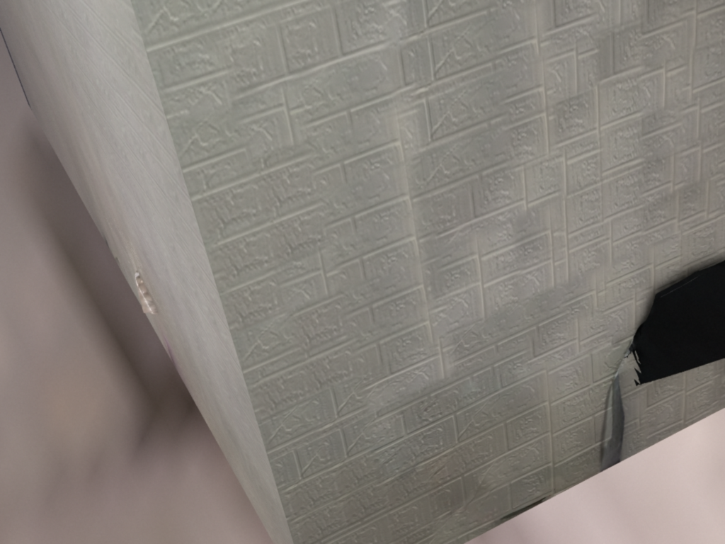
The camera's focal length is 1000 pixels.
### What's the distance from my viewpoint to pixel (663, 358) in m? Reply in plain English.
1.99m, roughly.

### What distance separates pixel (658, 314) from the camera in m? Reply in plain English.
I'd estimate 1.91m.

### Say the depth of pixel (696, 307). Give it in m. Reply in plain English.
1.95m, roughly.

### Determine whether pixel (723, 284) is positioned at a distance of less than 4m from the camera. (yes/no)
yes

